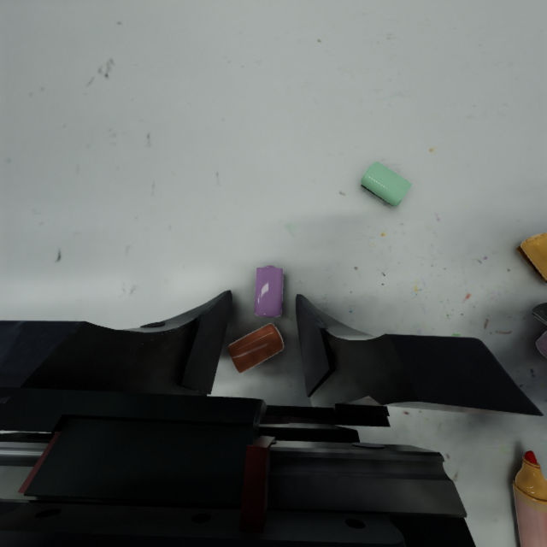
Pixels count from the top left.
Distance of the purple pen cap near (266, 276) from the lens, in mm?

140

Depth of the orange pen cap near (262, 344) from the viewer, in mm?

131

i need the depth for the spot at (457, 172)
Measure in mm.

175

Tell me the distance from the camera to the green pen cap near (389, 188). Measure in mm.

153

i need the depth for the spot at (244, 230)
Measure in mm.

165

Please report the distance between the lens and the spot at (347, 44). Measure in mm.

200

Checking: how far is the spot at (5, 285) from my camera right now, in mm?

156

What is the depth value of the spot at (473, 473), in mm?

135

